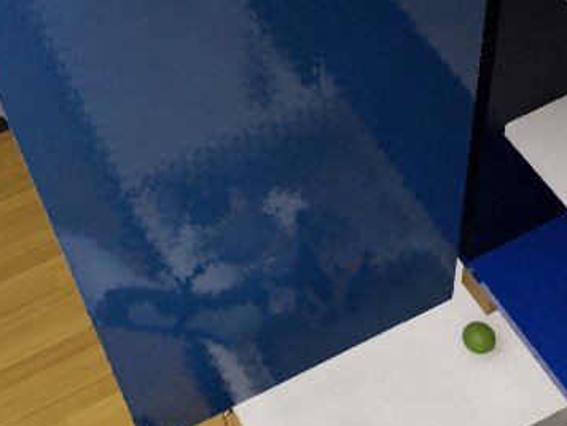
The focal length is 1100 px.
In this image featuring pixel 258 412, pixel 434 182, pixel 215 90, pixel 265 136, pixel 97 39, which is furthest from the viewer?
pixel 258 412

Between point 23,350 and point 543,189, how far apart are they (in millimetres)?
2098

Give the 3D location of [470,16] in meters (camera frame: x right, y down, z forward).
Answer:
(0.178, -0.186, 1.047)

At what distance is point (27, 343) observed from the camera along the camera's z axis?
3.147 metres

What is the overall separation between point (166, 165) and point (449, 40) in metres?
0.299

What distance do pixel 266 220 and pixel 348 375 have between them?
3.204ft

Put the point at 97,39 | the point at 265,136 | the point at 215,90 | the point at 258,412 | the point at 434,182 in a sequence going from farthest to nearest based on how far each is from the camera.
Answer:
1. the point at 258,412
2. the point at 434,182
3. the point at 265,136
4. the point at 215,90
5. the point at 97,39

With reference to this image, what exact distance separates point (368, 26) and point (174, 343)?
1.442 feet

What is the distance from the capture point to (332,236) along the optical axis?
121.8 cm

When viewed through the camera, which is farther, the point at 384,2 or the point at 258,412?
the point at 258,412

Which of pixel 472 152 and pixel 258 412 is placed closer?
pixel 472 152

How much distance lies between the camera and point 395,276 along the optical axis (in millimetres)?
1355

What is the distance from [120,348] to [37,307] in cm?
211.3

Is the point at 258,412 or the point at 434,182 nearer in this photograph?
the point at 434,182

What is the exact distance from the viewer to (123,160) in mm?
964

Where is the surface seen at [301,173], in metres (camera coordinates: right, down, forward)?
(0.018, -0.040, 1.103)

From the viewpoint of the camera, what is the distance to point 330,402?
2.025 meters

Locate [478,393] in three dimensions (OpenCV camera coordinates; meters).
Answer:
(0.359, 0.332, 2.016)

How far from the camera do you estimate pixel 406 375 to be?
6.715ft

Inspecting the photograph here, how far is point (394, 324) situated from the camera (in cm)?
145.0

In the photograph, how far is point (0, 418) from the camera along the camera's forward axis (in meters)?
3.013

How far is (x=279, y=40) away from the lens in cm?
94.6

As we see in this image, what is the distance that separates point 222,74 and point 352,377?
1.202 m
